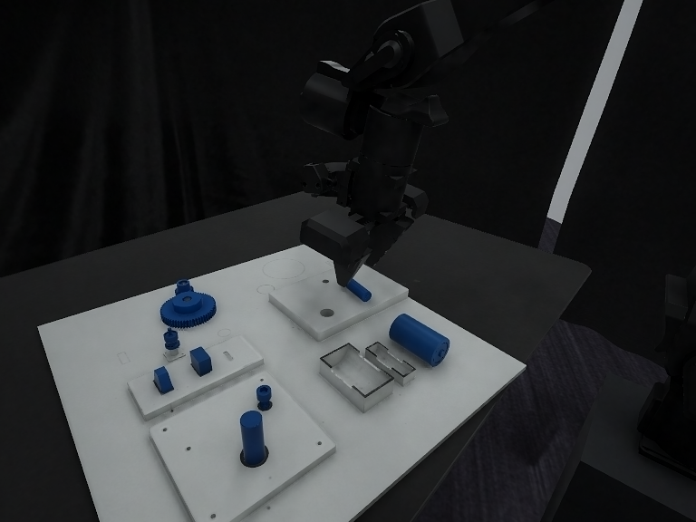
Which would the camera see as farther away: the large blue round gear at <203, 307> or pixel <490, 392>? The farther one is the large blue round gear at <203, 307>.
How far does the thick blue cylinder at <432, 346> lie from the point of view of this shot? Roughly 41.1 cm from the viewpoint.
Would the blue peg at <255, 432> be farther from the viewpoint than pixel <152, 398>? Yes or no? No.
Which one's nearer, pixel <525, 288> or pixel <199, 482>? Pixel <199, 482> is nearer the lens.
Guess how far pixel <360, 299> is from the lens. It's about 50.9 cm away.
